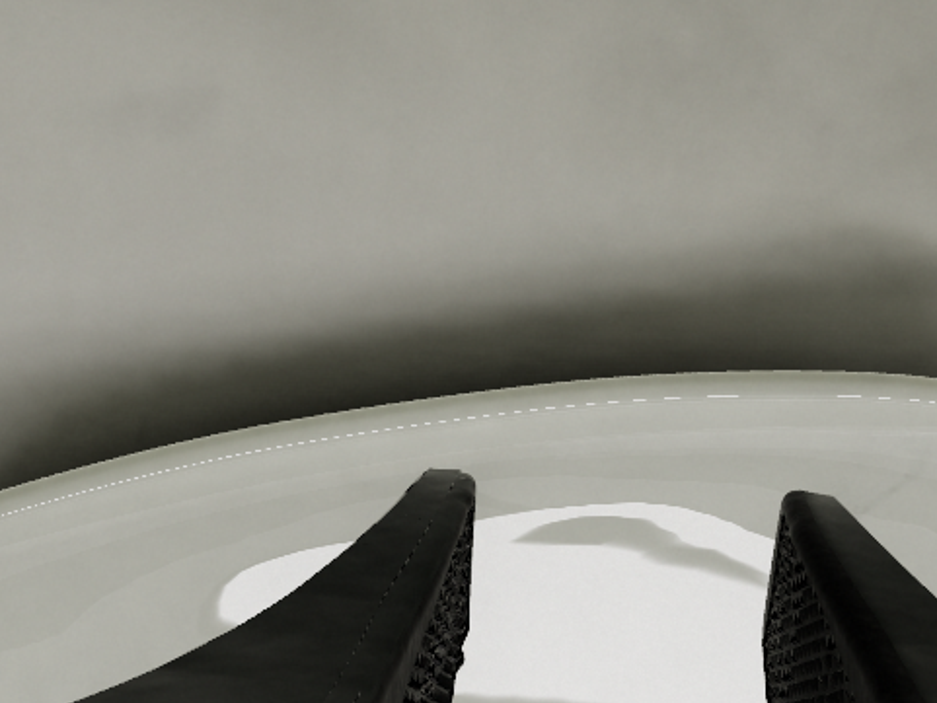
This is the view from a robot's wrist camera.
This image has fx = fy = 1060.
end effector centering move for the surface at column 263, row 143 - Left: 6.0 cm and up: 3.2 cm.
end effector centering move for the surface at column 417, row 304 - Left: 3.6 cm and up: 0.5 cm.
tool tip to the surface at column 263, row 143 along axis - 6.5 cm.
